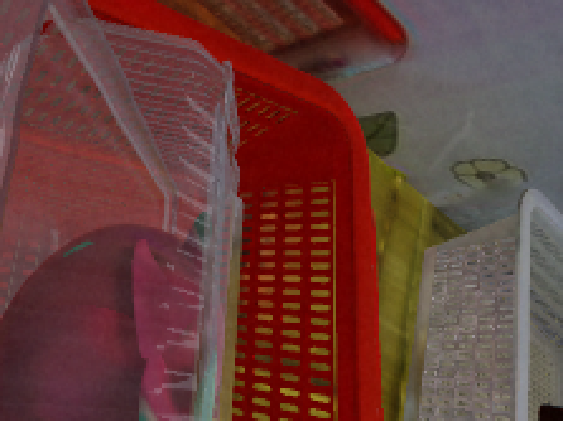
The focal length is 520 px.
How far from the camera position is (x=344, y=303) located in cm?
27.2

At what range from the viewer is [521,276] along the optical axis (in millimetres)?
409

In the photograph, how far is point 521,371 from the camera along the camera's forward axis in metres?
0.384

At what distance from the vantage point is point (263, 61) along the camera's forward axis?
0.783 ft

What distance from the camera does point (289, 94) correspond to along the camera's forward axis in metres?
0.252

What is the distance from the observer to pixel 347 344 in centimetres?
26.9

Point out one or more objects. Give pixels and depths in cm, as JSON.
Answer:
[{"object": "clear plastic box", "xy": [107, 286], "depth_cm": 8.0}]

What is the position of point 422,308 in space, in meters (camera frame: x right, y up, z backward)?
(0.112, -0.074, -0.492)

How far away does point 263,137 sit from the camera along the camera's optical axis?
288mm

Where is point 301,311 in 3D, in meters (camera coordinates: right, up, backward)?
(0.005, -0.046, -0.282)

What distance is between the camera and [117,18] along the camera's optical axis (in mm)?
182
